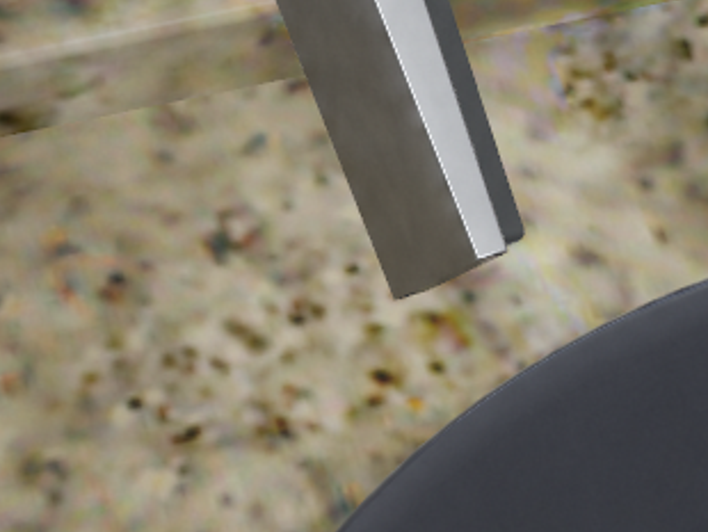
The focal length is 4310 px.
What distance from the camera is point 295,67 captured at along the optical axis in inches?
25.17

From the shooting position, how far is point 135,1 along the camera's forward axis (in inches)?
24.75

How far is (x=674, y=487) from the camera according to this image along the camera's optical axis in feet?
1.863

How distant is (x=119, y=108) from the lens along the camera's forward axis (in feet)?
2.090

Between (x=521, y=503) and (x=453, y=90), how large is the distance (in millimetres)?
99

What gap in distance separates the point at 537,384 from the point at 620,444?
0.056 feet

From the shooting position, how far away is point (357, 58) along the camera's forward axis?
0.476m

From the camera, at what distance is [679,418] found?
1.850ft

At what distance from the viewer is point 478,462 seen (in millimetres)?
548

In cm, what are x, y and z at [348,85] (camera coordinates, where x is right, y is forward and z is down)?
(-0.1, 48.1, -2.0)

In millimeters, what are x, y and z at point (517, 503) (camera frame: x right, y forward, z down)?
(21, 555, 30)

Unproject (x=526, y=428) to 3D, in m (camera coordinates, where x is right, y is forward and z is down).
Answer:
(0.022, 0.552, 0.021)

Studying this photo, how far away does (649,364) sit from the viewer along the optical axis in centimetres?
55.9

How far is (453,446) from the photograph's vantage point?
545 millimetres
